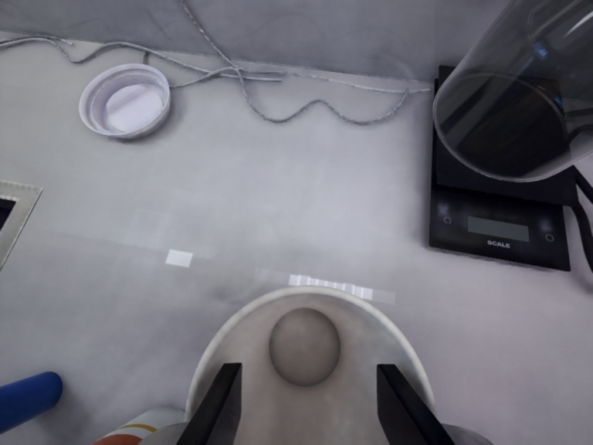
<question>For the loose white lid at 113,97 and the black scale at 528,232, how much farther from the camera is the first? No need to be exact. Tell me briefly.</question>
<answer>The loose white lid at 113,97 sits 6 centimeters further back.</answer>
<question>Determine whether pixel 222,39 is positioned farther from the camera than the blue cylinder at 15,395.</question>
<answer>yes</answer>
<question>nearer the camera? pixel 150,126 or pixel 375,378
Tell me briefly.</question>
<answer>Pixel 375,378 is nearer the lens.</answer>
